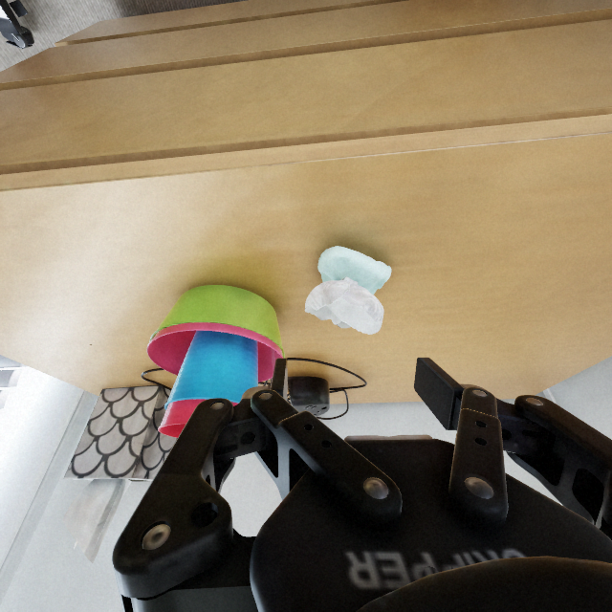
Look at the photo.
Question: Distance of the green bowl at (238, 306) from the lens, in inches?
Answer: About 8.6 in.

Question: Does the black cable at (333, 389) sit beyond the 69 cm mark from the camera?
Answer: No.

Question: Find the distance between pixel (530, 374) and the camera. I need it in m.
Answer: About 0.411 m.

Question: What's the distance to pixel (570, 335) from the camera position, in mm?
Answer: About 310 mm.

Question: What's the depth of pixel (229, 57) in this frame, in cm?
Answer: About 31.8 cm.

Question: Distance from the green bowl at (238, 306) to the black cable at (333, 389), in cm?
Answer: About 28.7 cm.

